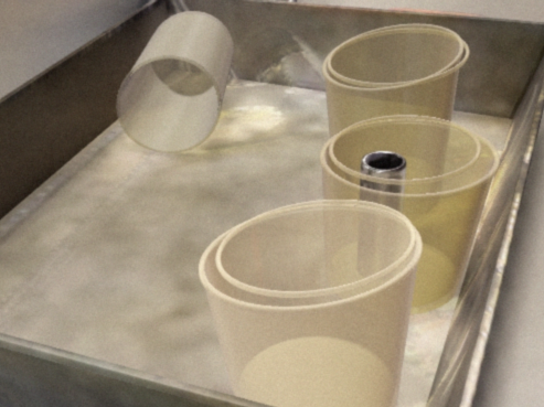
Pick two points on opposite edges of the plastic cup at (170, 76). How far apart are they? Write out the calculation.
Actual size ≈ 5.1 cm
Edges: (139, 56), (221, 109)
Size in the image = √((221 − 139)² + (109 − 56)²) = 98 px
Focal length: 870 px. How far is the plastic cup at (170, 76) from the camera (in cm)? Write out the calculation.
Distance = focal length × actual size ÷ size in the image = 870 × 5.1 ÷ 98 = 45.3 cm
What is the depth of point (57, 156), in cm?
44.8
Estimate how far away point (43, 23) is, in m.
0.638
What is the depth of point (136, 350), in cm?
32.9
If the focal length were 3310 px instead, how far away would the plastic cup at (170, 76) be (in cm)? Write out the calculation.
Distance = focal length × actual size ÷ size in the image = 3310 × 5.1 ÷ 98 = 172.3 cm
